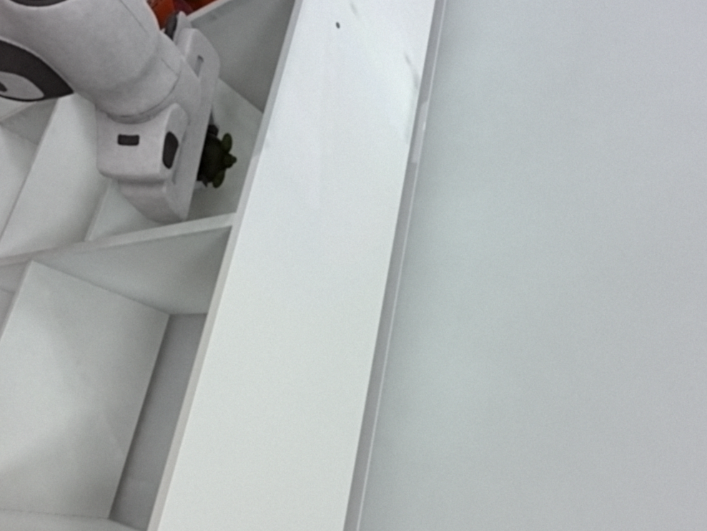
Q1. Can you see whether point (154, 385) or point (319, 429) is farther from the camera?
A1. point (154, 385)

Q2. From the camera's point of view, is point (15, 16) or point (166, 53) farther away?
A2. point (166, 53)

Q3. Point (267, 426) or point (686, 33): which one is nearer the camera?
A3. point (267, 426)

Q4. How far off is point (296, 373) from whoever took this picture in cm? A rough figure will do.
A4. ~49 cm

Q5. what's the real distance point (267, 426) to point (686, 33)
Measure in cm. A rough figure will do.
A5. ~51 cm

